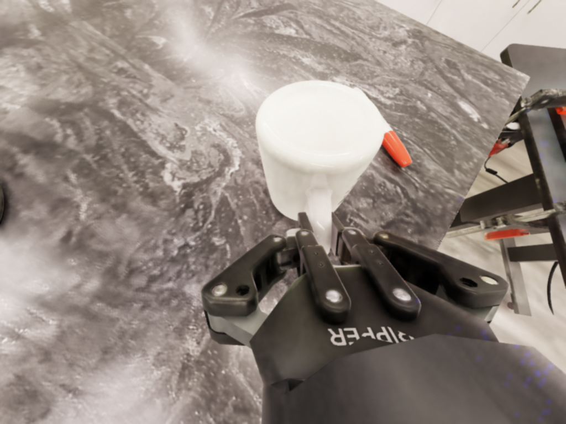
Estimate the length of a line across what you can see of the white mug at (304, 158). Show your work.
Physical size ≈ 12.7 cm
Edges: (279, 211), (340, 84)
Size in pixels = √((340 - 279)² + (211 - 84)²) = 141 px
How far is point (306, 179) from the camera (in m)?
0.139
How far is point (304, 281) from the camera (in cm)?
8.7
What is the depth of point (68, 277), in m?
0.215
